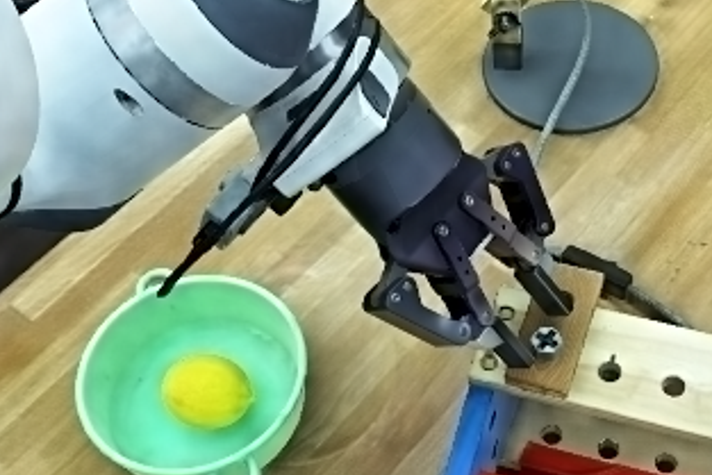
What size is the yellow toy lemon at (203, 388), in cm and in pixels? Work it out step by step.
True size ≈ 5.5 cm
Endpoints: (177, 362), (235, 420)
Size in pixels = √((235 − 177)² + (420 − 362)²) = 82 px
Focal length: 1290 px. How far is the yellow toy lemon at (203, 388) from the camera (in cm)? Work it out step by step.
Depth = focal length × true size ÷ size in pixels = 1290 × 5.5 ÷ 82 = 86.5 cm
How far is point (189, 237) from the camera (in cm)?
100.5
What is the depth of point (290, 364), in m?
0.93
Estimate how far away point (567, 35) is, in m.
1.11
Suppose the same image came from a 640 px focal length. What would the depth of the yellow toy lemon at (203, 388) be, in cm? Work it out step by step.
Depth = focal length × true size ÷ size in pixels = 640 × 5.5 ÷ 82 = 42.9 cm
